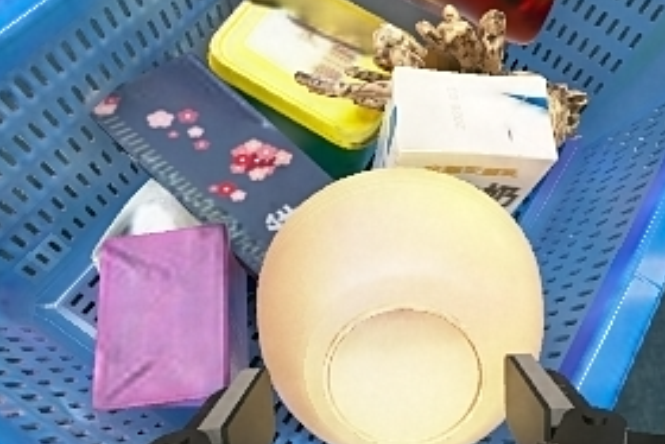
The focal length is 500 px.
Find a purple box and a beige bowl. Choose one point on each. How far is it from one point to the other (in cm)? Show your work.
Purple box: pixel (165, 319), depth ≈ 19.2 cm
Beige bowl: pixel (371, 307), depth ≈ 15.2 cm
Offset across the image ≈ 8.1 cm
Depth offset = 19.2 - 15.2 = 4.0 cm
Total distance = sqrt(offset across the image^2 + depth offset^2) = sqrt(8.1^2 + 4.0^2) = 9.0 cm
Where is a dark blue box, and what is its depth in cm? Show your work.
Location: (222, 150)
Edges: (174, 196), (258, 111)
Apparent size = sqrt((258 - 174)^2 + (196 - 111)^2) = 120 px
Actual size ≈ 5.5 cm
Depth = focal length * actual size / apparent size = 500 * 5.5 / 120 = 22.9 cm
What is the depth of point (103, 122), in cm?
22.3
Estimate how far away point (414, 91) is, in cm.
19.3
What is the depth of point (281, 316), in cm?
16.5
